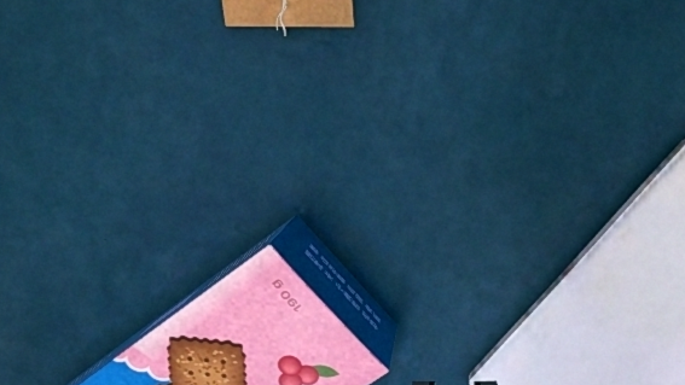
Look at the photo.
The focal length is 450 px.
Distance, the point at (x=85, y=198) to the point at (x=303, y=66)? [centimeters] -> roughly 15.9 centimeters
Compute the depth of the point at (x=247, y=303) in camera coordinates. [centimeters] -> roughly 26.1 centimeters
Guess how far the point at (x=303, y=66) is from the lens. [centimeters] -> roughly 26.0 centimeters
Between the point at (x=516, y=162) and the point at (x=666, y=149), what's the distance? [centimeters] -> roughly 8.8 centimeters
Distance from the point at (x=247, y=303) to the point at (x=498, y=56)? [centimeters] -> roughly 19.0 centimeters
From this vantage point, how far off is the point at (x=516, y=162)? [centimeters] -> roughly 24.7 centimeters
